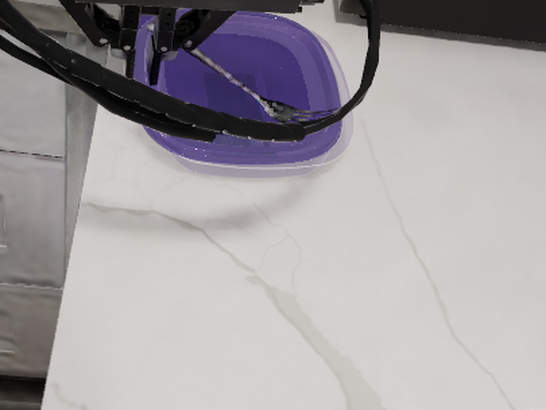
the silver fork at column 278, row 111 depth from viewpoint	695 mm
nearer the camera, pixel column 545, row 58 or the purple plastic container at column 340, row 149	the purple plastic container at column 340, row 149
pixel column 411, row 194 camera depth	735 mm
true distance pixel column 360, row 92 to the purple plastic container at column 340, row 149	219 mm
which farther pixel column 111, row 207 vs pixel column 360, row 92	pixel column 111, row 207
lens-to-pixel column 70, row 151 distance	1006 mm
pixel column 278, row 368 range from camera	613 mm
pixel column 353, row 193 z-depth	724 mm
